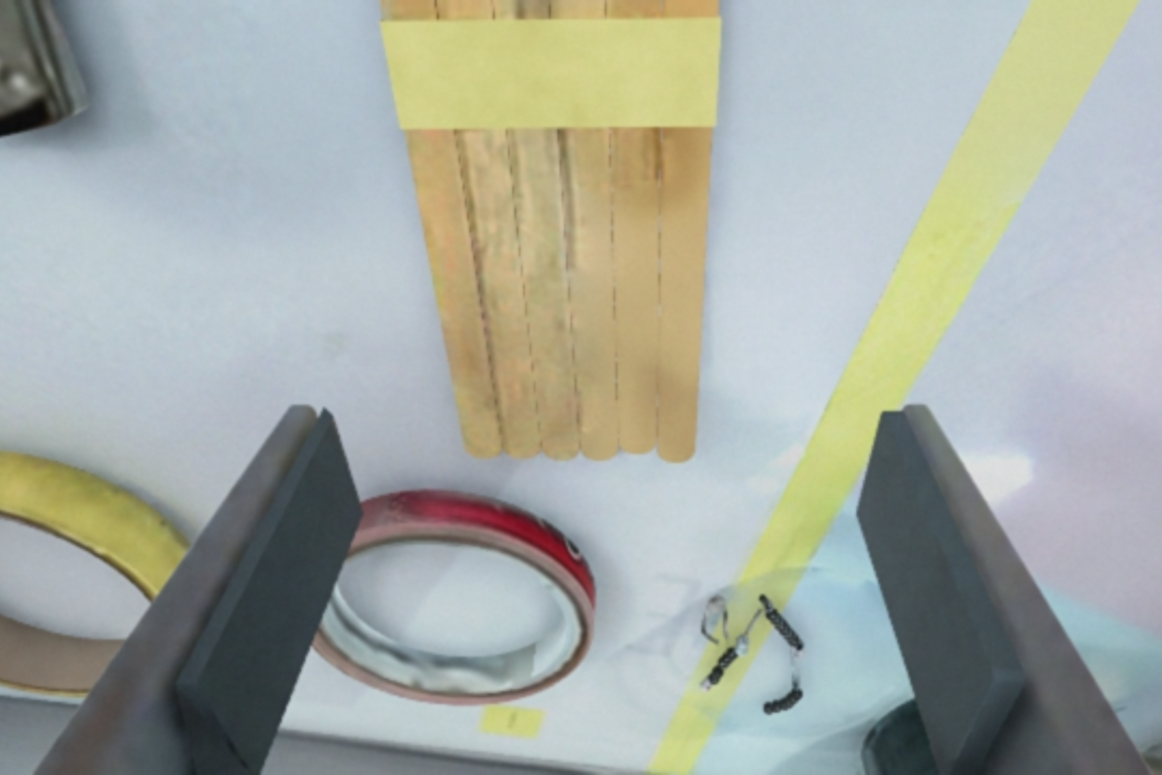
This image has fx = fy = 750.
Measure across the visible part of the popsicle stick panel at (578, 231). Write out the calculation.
Actual size ≈ 5.8 cm
Edge pixels: (423, 231), (707, 231)
Size in the image = 707 − 423 = 284 px
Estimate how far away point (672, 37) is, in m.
0.131
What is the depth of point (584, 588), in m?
0.208
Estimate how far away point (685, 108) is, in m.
0.138
